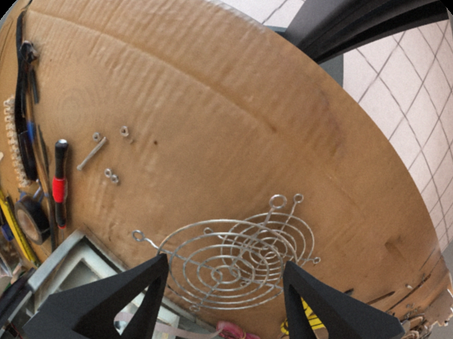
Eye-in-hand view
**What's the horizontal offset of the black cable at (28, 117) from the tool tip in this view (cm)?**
left by 19.5 centimetres

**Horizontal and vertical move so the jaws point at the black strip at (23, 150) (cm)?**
left by 21.5 centimetres, up by 7.9 centimetres

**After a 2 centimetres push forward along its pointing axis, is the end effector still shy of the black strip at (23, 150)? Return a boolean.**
true

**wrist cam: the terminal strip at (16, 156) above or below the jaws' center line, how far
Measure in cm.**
up by 7.4 centimetres

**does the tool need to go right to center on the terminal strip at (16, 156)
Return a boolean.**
false

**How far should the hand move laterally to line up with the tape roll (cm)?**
left by 22.4 centimetres

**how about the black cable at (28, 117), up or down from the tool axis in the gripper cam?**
up

